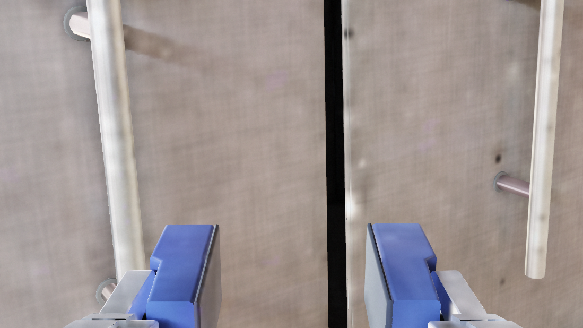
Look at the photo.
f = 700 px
Which object lies further away from the lens, the surface at (57,50) or the surface at (309,142)?
a. the surface at (309,142)
b. the surface at (57,50)
Answer: a
What is the distance between the camera and the surface at (383,276)?
a. 7.6 centimeters
b. 13.1 centimeters
c. 22.7 centimeters
Answer: b
Need to know how much deeper the surface at (439,236) is than the surface at (59,316).
a. 3.3 centimeters
b. 9.9 centimeters
c. 5.7 centimeters
d. 17.2 centimeters
Answer: b
Estimate how far from the lens the surface at (501,69) is.
a. 16.1 centimeters
b. 34.7 centimeters
c. 161.3 centimeters
d. 74.8 centimeters
Answer: b
What distance is the surface at (561,232) from the camera at?
a. 67.4 centimeters
b. 40.8 centimeters
Answer: b
